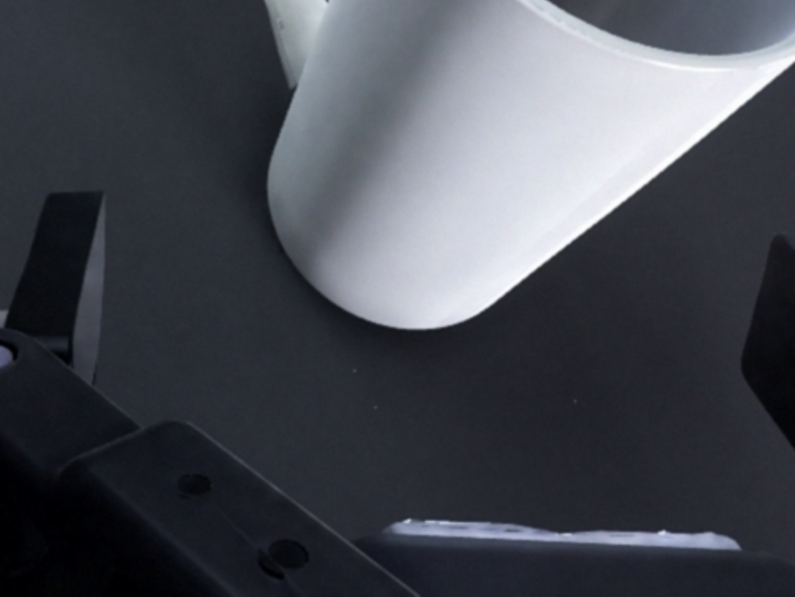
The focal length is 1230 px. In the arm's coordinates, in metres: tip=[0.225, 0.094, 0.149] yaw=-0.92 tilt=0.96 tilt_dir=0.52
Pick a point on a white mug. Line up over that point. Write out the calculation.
White mug: at (457, 61)
Spot straight below the gripper: (225, 478)
Gap right in the image ≈ 0.016 m
Gap up in the image ≈ 0.043 m
Image right, in the arm's axes = (cos(yaw), sin(yaw)) = (cos(-0.92), sin(-0.92)) = (0.606, -0.796)
Image up, in the arm's axes = (-sin(yaw), cos(yaw)) = (0.796, 0.606)
Move = gap right × image right + gap up × image up = 0.016 × (0.606, -0.796) + 0.043 × (0.796, 0.606) = (0.044, 0.013) m
Goal = tip + move = (0.225, 0.094) + (0.044, 0.013) = (0.269, 0.107) m
Distance to move = √(0.044² + 0.013²) = 0.046 m
Lined up already (within 0.02 m)? 0.046 ≥ 0.02, so no
